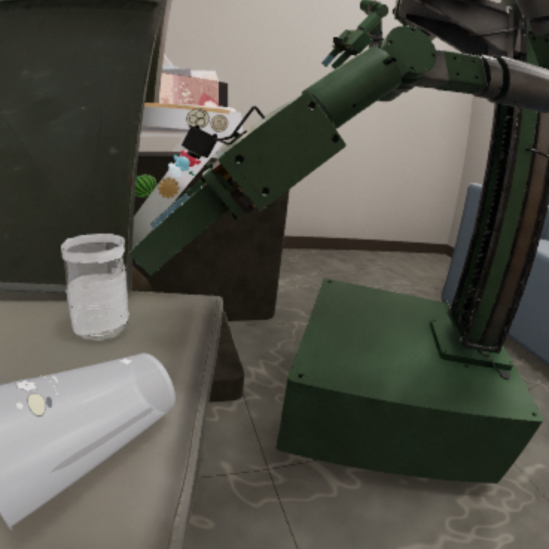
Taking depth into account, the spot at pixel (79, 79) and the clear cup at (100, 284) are 11.3 inches apart.
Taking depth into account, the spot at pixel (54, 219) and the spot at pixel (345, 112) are 14.5 inches apart.
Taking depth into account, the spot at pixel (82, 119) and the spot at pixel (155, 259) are 10.9 inches apart.
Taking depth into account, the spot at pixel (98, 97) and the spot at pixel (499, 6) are 27.6 inches apart.
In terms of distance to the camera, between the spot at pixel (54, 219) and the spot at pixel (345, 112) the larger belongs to the spot at pixel (54, 219).
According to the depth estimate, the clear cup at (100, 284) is 11.2 inches from the camera.
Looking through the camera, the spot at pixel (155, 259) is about 9.3 inches away.
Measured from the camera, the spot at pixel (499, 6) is 15.5 inches away.
